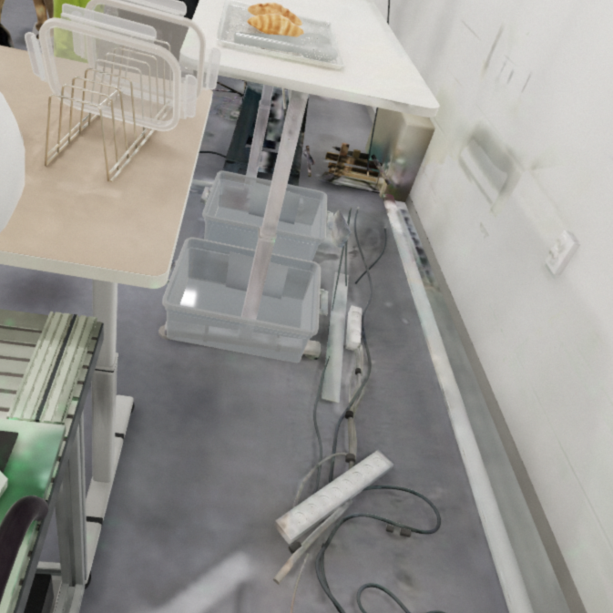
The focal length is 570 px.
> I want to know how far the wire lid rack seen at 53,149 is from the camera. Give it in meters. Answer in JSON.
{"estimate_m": 0.7}
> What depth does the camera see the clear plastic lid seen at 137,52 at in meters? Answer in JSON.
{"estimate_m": 0.7}
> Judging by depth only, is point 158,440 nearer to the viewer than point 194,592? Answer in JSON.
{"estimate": false}
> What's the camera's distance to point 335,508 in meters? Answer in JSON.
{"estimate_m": 1.5}
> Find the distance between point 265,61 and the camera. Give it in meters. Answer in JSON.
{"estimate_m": 1.3}
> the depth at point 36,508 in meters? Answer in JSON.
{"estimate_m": 0.5}
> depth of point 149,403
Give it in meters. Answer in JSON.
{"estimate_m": 1.6}
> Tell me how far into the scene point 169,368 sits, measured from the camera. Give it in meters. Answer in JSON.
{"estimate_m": 1.7}
